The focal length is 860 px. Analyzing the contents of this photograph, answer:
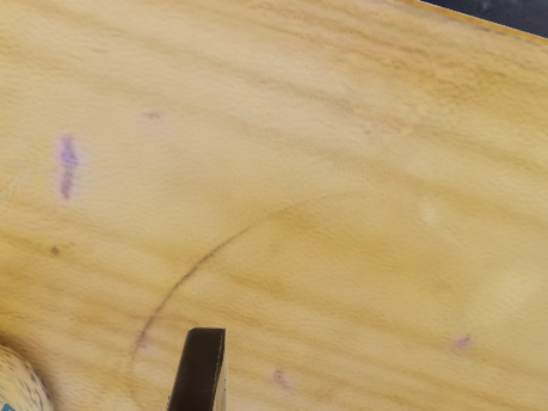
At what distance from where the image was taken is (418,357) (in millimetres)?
349

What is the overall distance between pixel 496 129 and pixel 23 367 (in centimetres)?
21.3

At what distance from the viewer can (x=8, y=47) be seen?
32.7cm

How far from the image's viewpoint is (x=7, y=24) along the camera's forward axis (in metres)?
0.325

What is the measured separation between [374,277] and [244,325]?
5.7cm

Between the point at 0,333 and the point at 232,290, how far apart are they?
0.101 metres

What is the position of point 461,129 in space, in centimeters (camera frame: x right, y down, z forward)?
(7.0, -2.8, 32.0)

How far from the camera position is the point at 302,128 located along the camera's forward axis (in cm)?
32.6

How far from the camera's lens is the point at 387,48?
0.314 metres

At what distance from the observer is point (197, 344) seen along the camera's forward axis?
0.481 feet

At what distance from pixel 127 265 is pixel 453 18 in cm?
16.0

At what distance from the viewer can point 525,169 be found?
32.2cm

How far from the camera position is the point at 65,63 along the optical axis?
32.7 cm

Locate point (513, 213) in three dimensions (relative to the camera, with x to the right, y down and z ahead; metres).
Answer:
(0.092, 0.003, 0.328)

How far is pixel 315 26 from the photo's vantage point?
31.4 centimetres

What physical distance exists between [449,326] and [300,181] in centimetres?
8.4

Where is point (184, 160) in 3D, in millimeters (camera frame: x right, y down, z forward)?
(-35, -17, 334)

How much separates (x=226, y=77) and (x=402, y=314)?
11.7 centimetres
